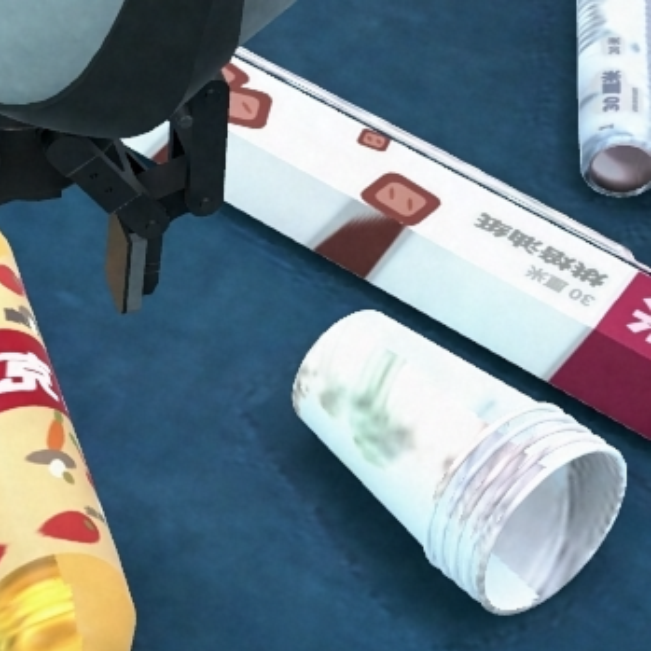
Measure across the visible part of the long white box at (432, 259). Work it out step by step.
Physical span ≈ 5.6 cm
Edges: (408, 303), (475, 184)
Span in pixels = √((475 - 408)² + (303 - 184)²) = 137 px
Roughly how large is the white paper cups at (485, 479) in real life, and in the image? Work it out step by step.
Physical span ≈ 12.8 cm
Edges: (311, 349), (589, 557)
Span in pixels = √((589 - 311)² + (557 - 349)²) = 347 px
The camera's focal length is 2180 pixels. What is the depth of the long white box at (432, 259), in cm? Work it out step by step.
Distance = focal length · physical span / span in pixels = 2180 · 5.6 / 137 = 89.1 cm
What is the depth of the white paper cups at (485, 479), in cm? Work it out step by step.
Distance = focal length · physical span / span in pixels = 2180 · 12.8 / 347 = 80.4 cm
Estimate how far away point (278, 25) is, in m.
1.03
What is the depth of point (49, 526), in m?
0.74
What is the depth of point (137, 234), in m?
0.72
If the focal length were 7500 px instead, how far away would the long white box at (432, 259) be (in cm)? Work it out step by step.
Distance = focal length · physical span / span in pixels = 7500 · 5.6 / 137 = 306.6 cm
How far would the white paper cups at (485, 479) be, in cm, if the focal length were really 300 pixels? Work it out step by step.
Distance = focal length · physical span / span in pixels = 300 · 12.8 / 347 = 11.1 cm
